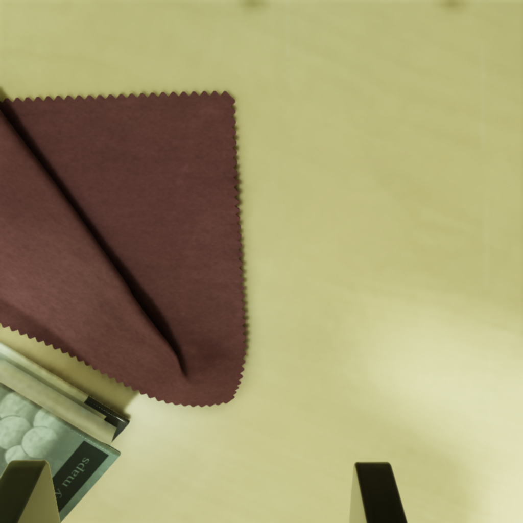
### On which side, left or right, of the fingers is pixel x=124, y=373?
Left.

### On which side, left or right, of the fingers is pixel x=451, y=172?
Right.

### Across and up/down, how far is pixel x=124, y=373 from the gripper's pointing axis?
5.2 cm left, 6.1 cm down.

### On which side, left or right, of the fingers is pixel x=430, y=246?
Right.

